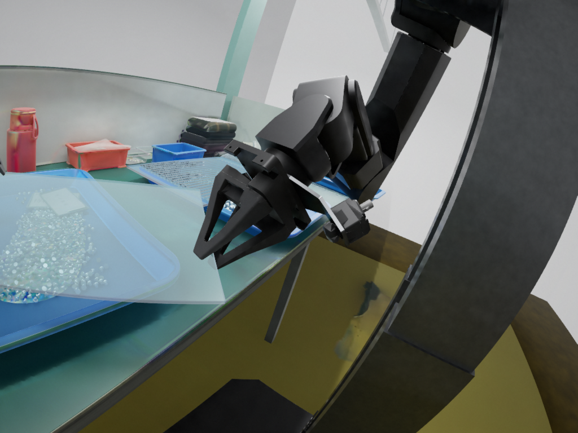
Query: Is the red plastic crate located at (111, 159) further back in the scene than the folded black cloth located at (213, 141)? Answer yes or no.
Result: no
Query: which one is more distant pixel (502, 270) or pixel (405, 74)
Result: pixel (405, 74)
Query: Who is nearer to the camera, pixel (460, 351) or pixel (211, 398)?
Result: pixel (460, 351)
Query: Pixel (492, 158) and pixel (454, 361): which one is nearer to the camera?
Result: pixel (492, 158)
